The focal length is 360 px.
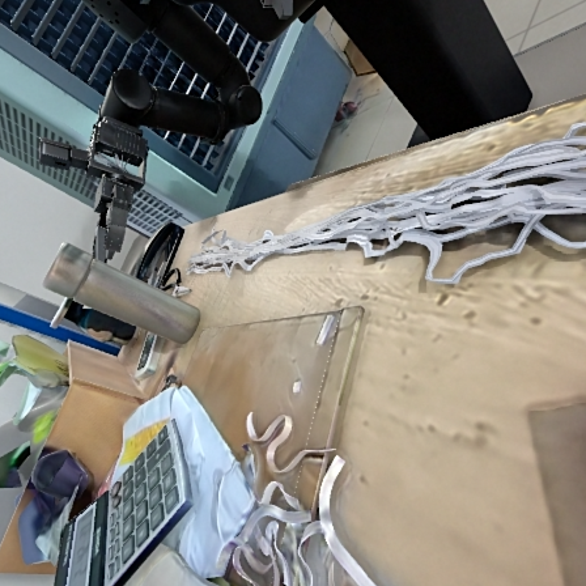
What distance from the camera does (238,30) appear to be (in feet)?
5.561

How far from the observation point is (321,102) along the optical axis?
6.269ft

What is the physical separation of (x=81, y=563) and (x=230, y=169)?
146.7 centimetres

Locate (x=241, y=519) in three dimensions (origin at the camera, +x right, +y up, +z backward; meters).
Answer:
(-0.041, -0.172, -0.247)

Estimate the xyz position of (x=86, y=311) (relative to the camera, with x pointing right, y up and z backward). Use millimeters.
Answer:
(-424, -51, -702)

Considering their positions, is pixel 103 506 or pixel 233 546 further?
pixel 103 506

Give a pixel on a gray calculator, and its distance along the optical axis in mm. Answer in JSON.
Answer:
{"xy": [96, 535], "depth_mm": 338}

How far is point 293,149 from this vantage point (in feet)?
5.876

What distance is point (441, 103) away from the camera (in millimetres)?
851

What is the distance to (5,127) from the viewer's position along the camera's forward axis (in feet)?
4.387

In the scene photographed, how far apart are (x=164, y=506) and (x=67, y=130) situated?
1.325 metres

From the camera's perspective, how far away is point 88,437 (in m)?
0.459

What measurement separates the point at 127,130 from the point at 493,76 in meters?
0.751

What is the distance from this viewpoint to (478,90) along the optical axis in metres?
0.812

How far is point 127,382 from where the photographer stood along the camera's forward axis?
1.895 feet

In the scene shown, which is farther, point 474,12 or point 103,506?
point 474,12

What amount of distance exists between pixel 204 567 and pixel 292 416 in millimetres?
133

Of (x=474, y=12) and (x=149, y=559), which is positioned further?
(x=474, y=12)
